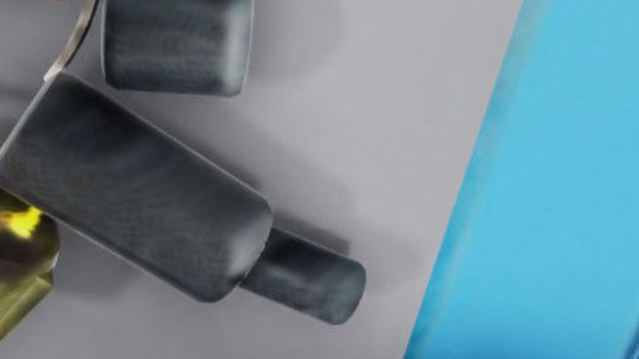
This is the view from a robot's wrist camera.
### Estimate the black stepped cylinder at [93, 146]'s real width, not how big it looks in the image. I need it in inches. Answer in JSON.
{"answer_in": 0.5}

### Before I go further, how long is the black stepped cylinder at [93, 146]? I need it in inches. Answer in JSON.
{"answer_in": 1.4}

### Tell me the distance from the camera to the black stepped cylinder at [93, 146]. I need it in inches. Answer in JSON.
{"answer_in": 2.8}

